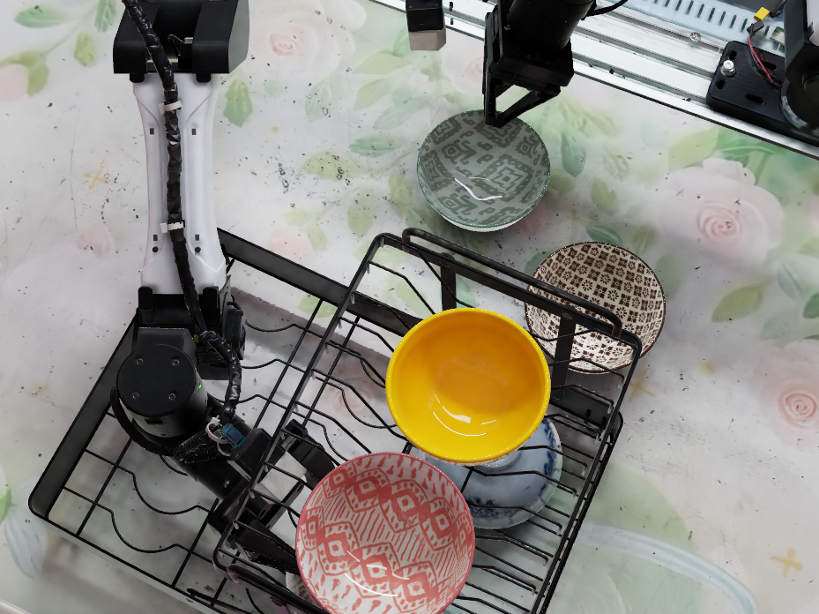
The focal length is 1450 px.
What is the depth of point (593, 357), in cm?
124.7
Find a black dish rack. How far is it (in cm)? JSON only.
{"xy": [298, 276], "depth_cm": 125.7}
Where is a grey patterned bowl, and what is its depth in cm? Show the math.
Position in the image: (506, 168)
Edge pixels: (439, 124), (527, 212)
Apparent size = sqrt((527 - 439)**2 + (212 - 124)**2) = 124 px
True size ~ 11.6 cm
Distance = focal length * true size / apparent size = 1450 * 11.6 / 124 = 135.6 cm
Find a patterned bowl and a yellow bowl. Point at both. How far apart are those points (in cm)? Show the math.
Patterned bowl: pixel (355, 557), depth ~ 98.7 cm
Yellow bowl: pixel (481, 366), depth ~ 104.1 cm
Difference in the image plane ~ 15.2 cm
Depth difference = 104.1 - 98.7 = 5.4 cm
Distance = sqrt(difference in the image plane**2 + depth difference**2) = sqrt(15.2**2 + 5.4**2) = 16.1 cm
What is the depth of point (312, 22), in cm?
143.9
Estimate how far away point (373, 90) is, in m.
1.399
